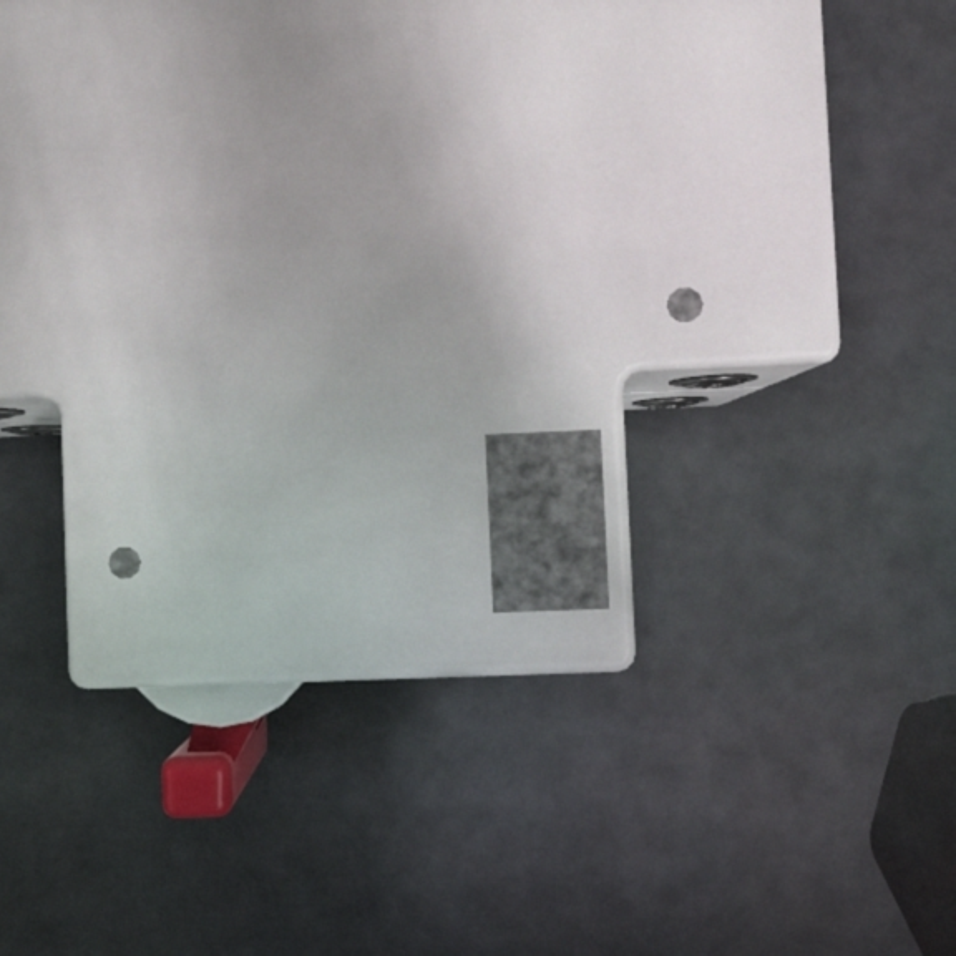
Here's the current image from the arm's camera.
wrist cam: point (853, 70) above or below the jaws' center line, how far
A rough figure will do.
3 centimeters up
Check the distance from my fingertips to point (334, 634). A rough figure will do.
about 2 centimeters
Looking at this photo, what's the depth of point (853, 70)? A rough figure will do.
about 14 centimeters
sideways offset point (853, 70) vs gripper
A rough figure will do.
5 centimeters right
